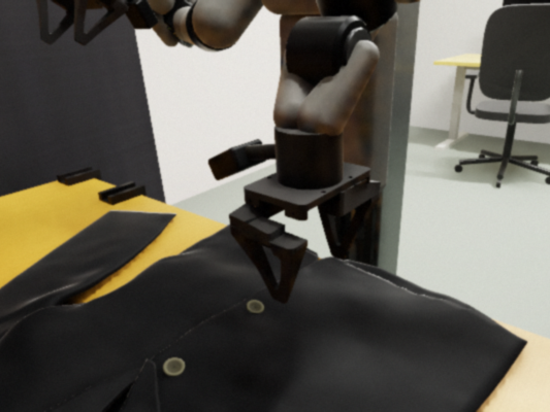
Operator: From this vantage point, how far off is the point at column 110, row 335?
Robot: Approximately 50.1 cm
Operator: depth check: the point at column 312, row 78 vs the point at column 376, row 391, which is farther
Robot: The point at column 376, row 391
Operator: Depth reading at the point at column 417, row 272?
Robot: Approximately 198.7 cm
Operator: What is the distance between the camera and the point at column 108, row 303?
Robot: Approximately 54.5 cm
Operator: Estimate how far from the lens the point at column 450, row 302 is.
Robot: Approximately 52.9 cm
